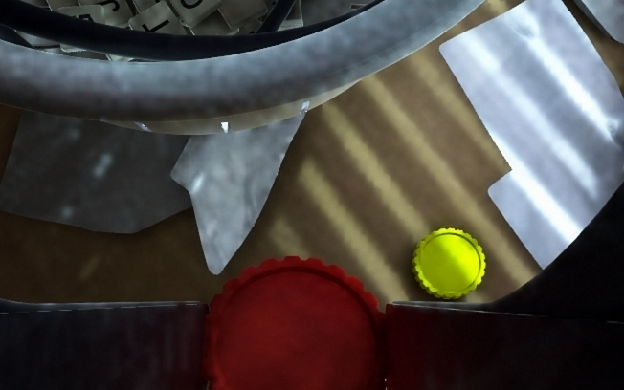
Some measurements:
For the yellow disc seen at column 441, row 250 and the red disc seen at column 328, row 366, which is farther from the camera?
The yellow disc.

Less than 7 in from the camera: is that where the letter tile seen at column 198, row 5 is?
No.

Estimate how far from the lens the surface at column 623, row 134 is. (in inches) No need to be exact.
13 in.

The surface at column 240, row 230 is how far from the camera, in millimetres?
290 mm.

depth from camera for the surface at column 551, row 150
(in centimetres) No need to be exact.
32 cm.

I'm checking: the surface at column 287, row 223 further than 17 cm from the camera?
Yes.

